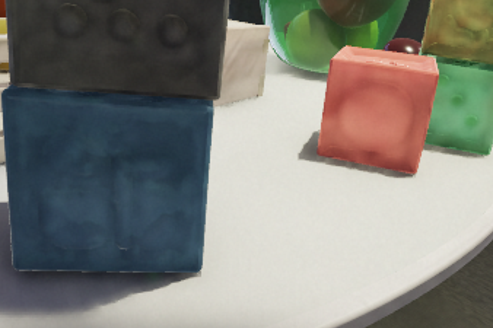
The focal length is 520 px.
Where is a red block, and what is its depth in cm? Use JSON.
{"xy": [365, 110], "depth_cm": 26.4}
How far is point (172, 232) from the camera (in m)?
0.154
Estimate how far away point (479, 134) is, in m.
0.317
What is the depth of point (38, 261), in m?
0.149
